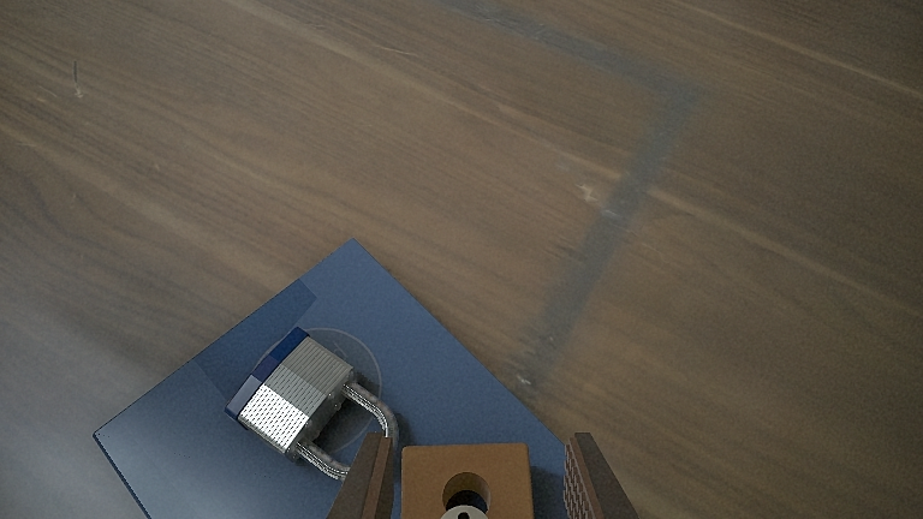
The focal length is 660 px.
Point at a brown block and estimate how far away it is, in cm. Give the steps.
Pixel: (498, 488)
Opposite edges: (401, 481), (531, 481)
Span in pixels = 531 - 401 = 130 px
Physical span ~ 5.3 cm
Distance = focal length * physical span / span in pixels = 660 * 5.3 / 130 = 26.9 cm
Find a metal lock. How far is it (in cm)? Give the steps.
Pixel: (292, 375)
Opposite edges: (287, 458), (354, 371)
Span in pixels = sqrt((354 - 287)**2 + (458 - 371)**2) = 110 px
Physical span ~ 4.8 cm
Distance = focal length * physical span / span in pixels = 660 * 4.8 / 110 = 28.8 cm
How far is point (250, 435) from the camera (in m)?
0.32
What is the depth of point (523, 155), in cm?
42.9
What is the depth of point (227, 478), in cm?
30.5
